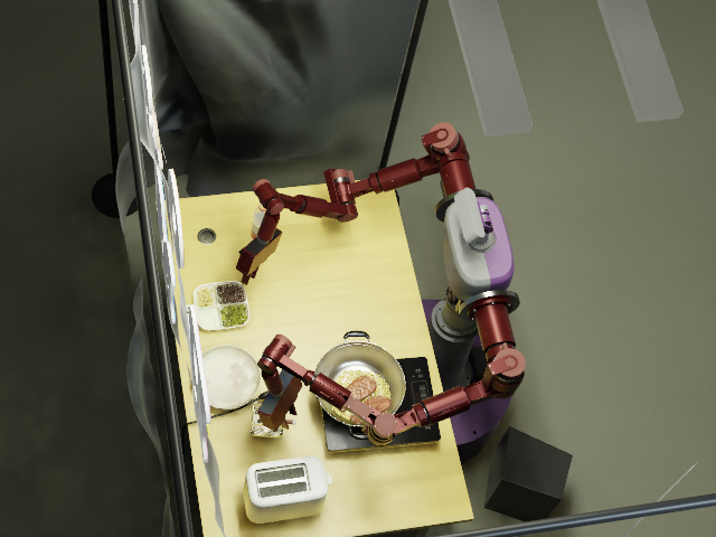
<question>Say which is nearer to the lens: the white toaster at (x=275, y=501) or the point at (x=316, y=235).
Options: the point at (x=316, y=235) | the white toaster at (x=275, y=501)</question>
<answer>the white toaster at (x=275, y=501)</answer>
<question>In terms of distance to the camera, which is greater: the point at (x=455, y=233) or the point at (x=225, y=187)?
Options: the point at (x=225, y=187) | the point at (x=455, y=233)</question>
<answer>the point at (x=225, y=187)</answer>
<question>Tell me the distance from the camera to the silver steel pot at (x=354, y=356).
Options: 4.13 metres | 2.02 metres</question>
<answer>4.13 metres</answer>
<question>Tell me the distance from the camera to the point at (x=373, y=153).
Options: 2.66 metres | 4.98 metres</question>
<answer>4.98 metres</answer>
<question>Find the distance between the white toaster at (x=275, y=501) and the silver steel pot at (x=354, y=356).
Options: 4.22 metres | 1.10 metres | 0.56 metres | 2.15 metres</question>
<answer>0.56 metres</answer>
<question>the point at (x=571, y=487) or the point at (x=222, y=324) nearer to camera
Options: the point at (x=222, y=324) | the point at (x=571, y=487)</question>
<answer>the point at (x=222, y=324)</answer>
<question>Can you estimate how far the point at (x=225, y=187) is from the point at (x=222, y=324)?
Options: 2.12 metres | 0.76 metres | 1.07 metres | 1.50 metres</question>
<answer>1.07 metres</answer>
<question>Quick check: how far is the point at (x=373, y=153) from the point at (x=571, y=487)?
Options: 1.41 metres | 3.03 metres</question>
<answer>1.41 metres</answer>
